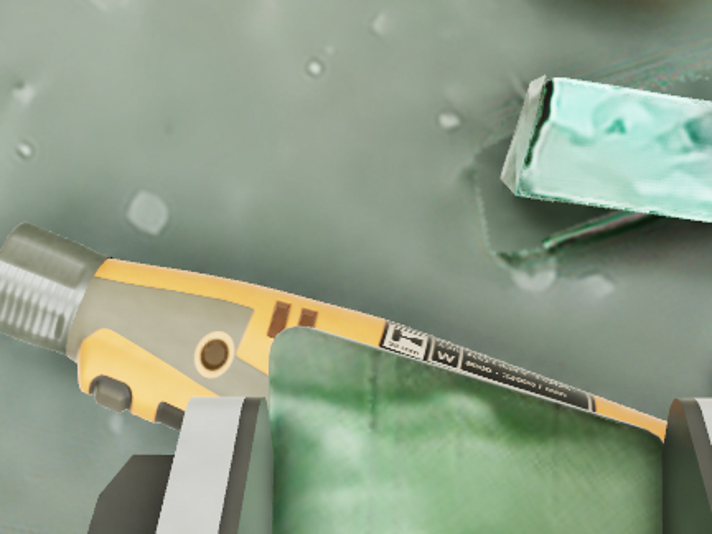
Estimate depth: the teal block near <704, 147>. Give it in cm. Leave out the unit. 23.2
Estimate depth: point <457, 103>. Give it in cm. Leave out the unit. 26.4
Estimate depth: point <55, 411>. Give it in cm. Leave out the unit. 27.5
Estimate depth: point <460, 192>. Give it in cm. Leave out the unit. 26.6
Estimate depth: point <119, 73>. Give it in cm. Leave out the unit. 26.6
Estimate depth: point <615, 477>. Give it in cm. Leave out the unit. 11.4
